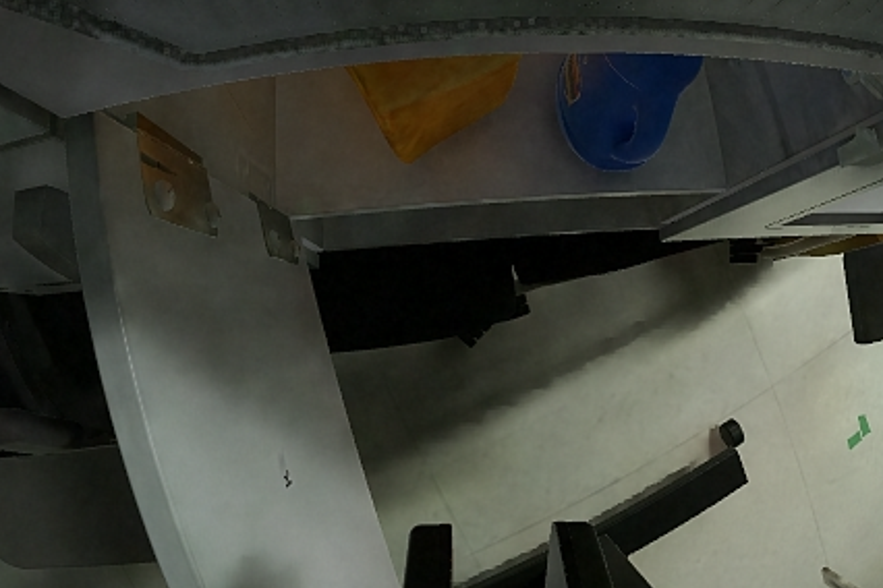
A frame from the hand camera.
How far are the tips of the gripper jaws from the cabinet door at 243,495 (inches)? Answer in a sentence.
That's about 3.2 in.

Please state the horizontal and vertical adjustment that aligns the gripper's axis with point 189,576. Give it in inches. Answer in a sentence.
Jog 2.5 in left and 0.7 in down.

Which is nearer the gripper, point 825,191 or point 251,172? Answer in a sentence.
Point 251,172 — that one's closer.

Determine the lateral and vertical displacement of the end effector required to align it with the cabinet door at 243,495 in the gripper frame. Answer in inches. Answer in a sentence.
The gripper should go 2.5 in left and 0.8 in down.

